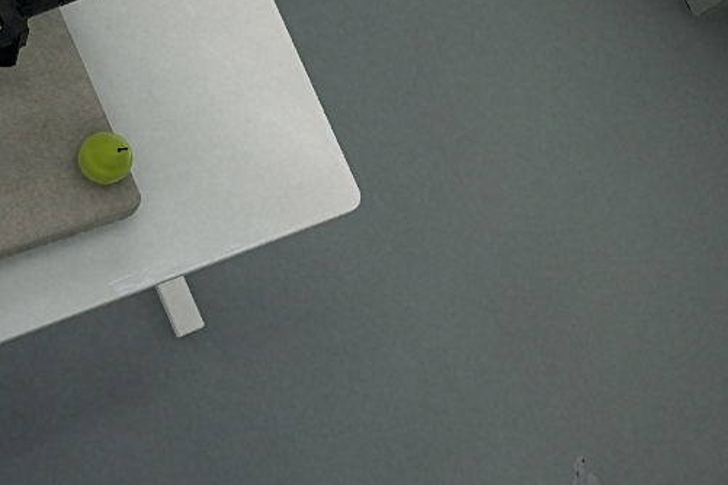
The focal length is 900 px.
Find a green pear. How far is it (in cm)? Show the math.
Location: (105, 167)
Edges: (84, 143), (127, 172)
Size in the image = sqrt((127 - 84)^2 + (172 - 143)^2) = 52 px
Physical size: about 6.7 cm
Depth = focal length * physical size / size in the image = 900 * 6.7 / 52 = 116.0 cm
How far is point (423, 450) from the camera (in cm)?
230.4
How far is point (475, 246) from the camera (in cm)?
258.4
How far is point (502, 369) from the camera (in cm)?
250.4
